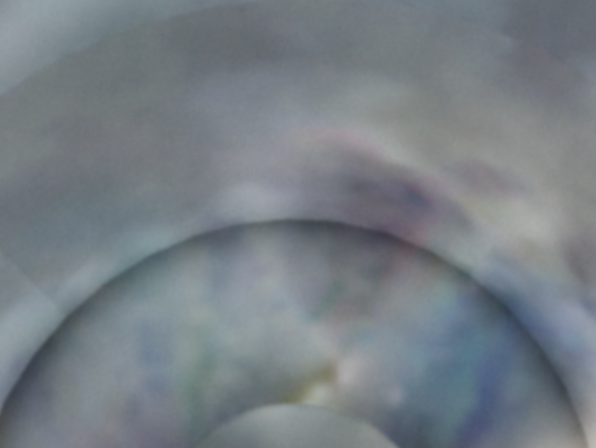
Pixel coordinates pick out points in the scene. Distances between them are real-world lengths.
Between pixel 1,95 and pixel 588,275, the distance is 3.5 centimetres.
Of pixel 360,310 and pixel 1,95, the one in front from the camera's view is pixel 1,95.
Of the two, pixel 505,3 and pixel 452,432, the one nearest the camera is pixel 505,3.
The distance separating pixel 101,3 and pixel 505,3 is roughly 2.0 centimetres.
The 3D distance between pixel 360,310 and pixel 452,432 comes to 0.9 centimetres.
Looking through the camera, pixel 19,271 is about 9.6 centimetres away.
